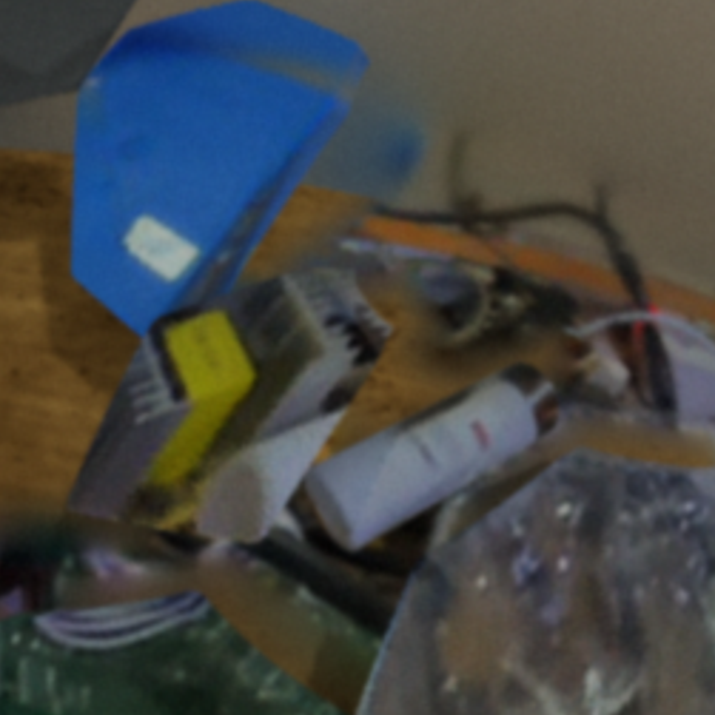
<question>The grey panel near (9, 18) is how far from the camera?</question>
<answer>17.4 centimeters</answer>
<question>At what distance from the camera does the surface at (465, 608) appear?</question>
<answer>13.1 centimeters</answer>
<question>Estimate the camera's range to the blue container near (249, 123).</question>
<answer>16.9 centimeters</answer>
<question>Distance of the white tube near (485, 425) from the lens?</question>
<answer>17.8 centimeters</answer>
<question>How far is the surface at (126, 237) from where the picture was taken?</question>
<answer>16.6 centimeters</answer>
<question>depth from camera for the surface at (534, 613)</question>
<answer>12.5 centimeters</answer>
